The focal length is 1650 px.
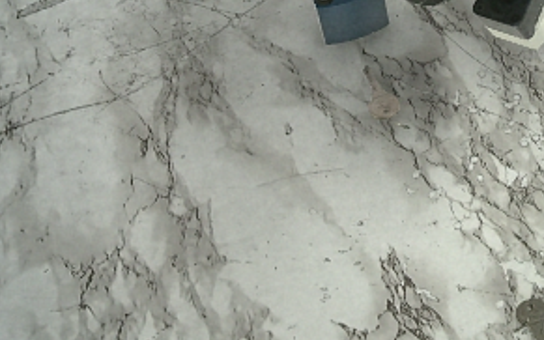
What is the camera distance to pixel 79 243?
3.355 ft

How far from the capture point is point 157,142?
3.457 feet

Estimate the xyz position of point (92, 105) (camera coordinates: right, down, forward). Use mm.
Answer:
(-116, -42, 1079)

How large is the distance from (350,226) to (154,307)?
126mm

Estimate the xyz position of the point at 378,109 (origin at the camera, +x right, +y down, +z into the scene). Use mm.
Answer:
(67, -38, 1034)

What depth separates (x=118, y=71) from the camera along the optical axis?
3.578 feet

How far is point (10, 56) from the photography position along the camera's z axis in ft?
3.654

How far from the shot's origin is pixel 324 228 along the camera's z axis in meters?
0.996

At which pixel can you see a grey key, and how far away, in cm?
[528,316], 93.6 cm

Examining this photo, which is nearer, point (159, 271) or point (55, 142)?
point (159, 271)

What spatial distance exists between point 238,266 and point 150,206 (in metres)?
0.074

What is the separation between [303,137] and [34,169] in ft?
0.566

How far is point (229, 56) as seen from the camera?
1081 mm

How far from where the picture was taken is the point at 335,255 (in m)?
0.985

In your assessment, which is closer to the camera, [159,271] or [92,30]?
[159,271]

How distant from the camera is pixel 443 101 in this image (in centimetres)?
103.1

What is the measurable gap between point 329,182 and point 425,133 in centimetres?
6.7
